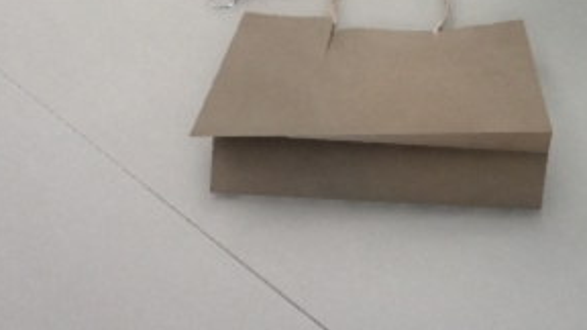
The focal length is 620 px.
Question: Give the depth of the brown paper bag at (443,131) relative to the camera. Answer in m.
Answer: It's roughly 0.335 m from the lens.

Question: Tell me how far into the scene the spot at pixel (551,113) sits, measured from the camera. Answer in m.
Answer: About 0.405 m.

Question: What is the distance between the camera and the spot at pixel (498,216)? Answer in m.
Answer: About 0.368 m from the camera.

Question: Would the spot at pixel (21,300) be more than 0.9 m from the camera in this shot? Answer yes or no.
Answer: no

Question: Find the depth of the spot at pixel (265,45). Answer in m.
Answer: About 0.438 m from the camera.

